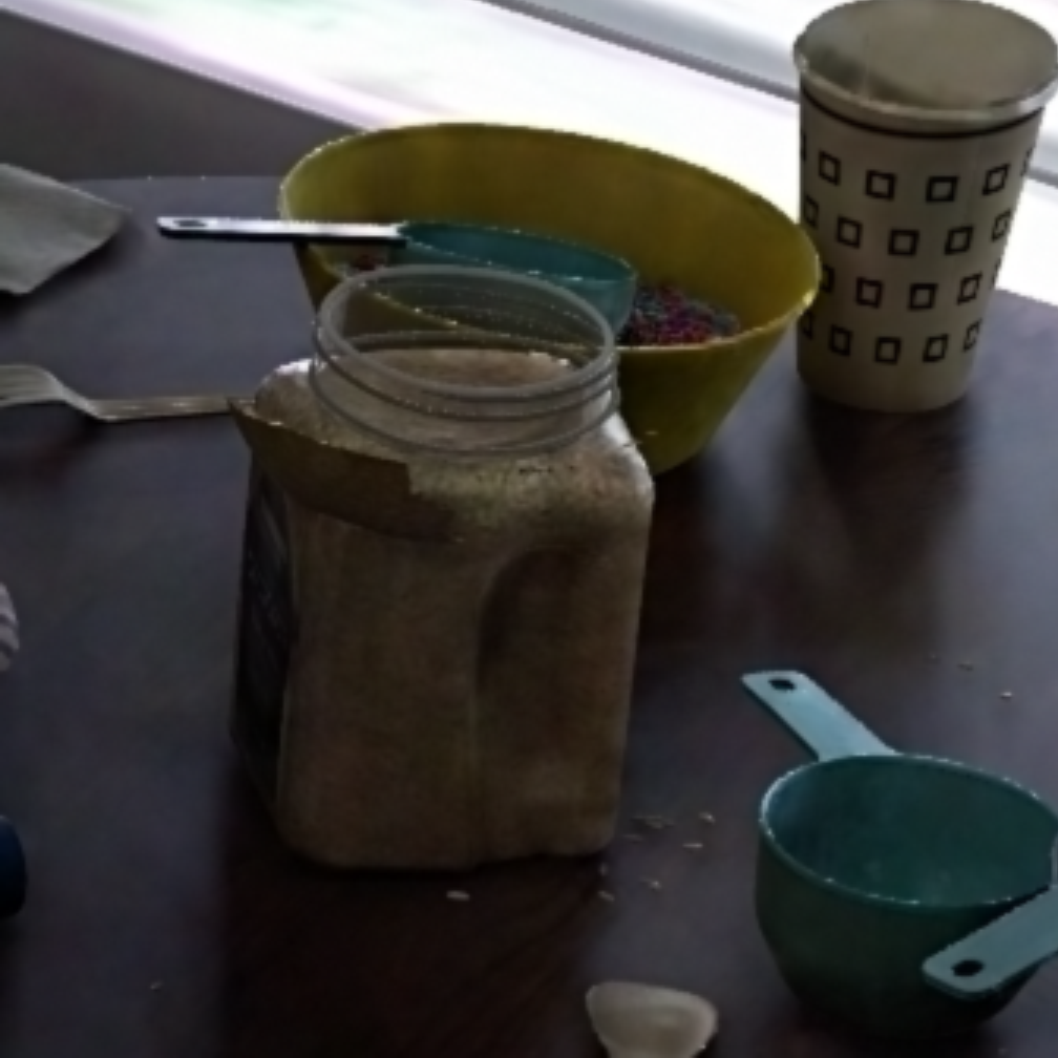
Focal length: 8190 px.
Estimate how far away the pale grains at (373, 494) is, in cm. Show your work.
Physical size ≈ 7.3 cm
Endpoints: (233, 416), (456, 541)
Size in the image = sqrt((456 - 233)^2 + (541 - 416)^2) = 256 px
Distance from the camera = focal length * physical size / size in the image = 8190 * 7.3 / 256 = 233.5 cm
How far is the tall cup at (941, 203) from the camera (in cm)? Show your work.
Physical size ≈ 7.3 cm
Endpoints: (797, 203), (1019, 203)
Size in the image = 1019 - 797 = 222 px
Distance from the camera = focal length * physical size / size in the image = 8190 * 7.3 / 222 = 269.3 cm
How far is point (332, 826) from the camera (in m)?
2.348
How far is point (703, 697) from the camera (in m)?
2.497
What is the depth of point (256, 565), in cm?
237.6
